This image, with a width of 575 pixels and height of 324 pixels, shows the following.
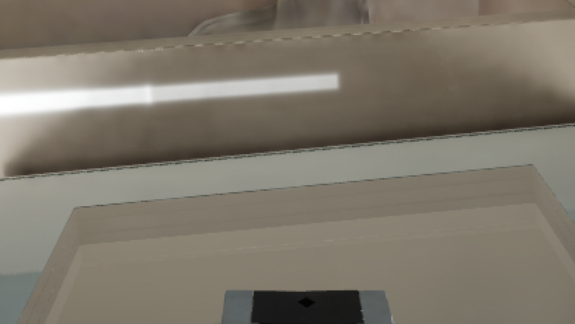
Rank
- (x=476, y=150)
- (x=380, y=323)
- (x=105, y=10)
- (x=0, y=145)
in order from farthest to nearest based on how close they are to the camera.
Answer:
(x=105, y=10) → (x=0, y=145) → (x=476, y=150) → (x=380, y=323)

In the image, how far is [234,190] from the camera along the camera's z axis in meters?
0.581

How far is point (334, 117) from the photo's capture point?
2.119 ft

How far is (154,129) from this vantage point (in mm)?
648

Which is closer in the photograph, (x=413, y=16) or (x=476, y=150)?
(x=476, y=150)

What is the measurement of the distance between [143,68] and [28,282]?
0.615 feet

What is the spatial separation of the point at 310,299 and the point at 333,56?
0.455m

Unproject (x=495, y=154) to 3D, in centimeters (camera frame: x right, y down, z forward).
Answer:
(11.6, -0.4, 59.5)

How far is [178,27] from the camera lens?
3.723ft

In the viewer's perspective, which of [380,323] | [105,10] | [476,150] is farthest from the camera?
[105,10]

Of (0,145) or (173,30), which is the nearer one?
(0,145)

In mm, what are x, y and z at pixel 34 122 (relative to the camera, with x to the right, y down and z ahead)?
(-153, -24, 646)

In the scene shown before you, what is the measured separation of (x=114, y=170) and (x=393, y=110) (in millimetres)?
171

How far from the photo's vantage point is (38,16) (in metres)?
1.130

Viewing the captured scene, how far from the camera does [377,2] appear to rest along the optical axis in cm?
112.7

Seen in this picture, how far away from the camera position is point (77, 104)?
2.108ft

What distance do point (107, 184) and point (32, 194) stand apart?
0.139ft

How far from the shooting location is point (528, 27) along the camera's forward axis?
2.063ft

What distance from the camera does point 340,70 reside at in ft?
2.089

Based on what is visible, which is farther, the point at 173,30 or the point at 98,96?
the point at 173,30

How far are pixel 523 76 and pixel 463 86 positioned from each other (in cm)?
3.6

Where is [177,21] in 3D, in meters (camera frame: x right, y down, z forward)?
(-0.117, -0.148, 1.133)

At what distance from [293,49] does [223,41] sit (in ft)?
0.138
